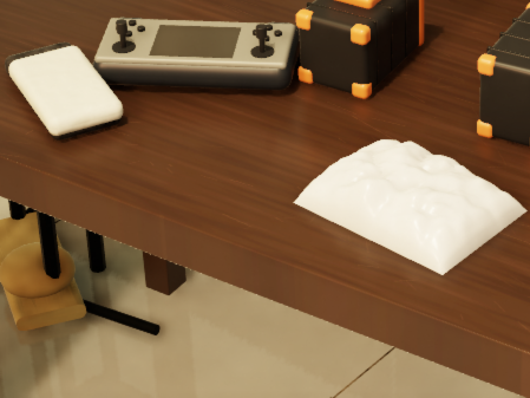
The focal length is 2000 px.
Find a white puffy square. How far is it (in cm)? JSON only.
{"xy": [400, 180], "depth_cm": 180.0}
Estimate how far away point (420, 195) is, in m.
1.78
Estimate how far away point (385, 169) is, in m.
1.81
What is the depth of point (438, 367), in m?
2.79
